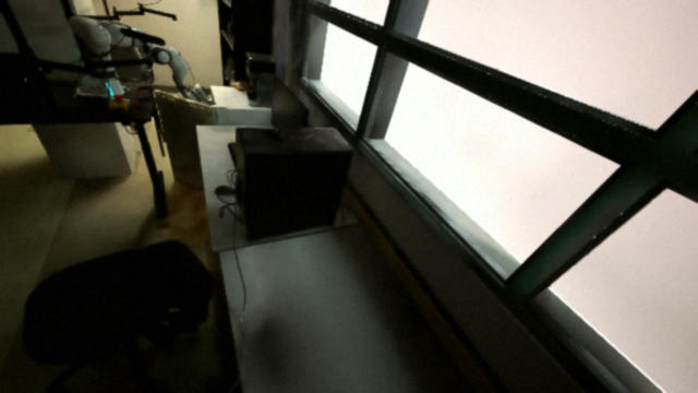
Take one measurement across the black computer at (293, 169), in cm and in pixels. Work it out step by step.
True size ≈ 51.7 cm
Edges: (293, 128), (293, 232)
Size in pixels = 232 - 128 = 104 px
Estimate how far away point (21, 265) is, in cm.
159.9
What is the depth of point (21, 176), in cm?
211.9
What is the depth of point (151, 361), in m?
1.38
